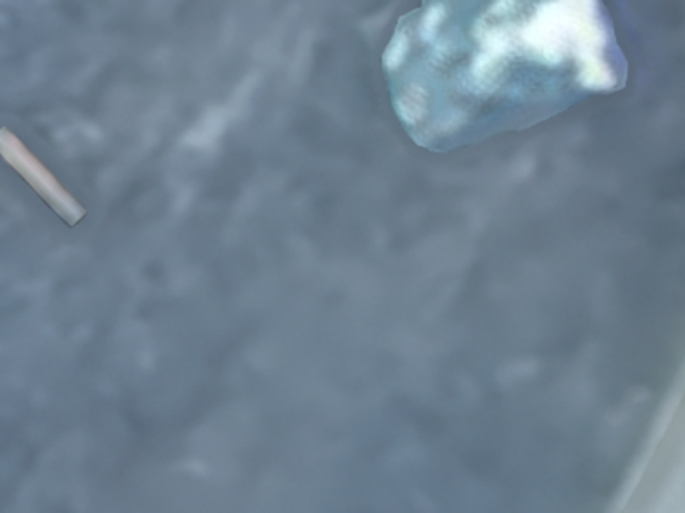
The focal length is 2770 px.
| the point at (146,151) observed depth | 85.1 centimetres |
| the point at (158,153) depth estimate | 85.0 centimetres |
| the point at (81,329) to the point at (174,50) straight line | 9.1 centimetres |
| the point at (148,10) z distance from camera | 85.8 centimetres |
| sensor-to-point at (121,143) distance | 85.2 centimetres |
| the point at (174,50) observed depth | 85.5 centimetres |
| range to the point at (233,40) | 85.5 centimetres |
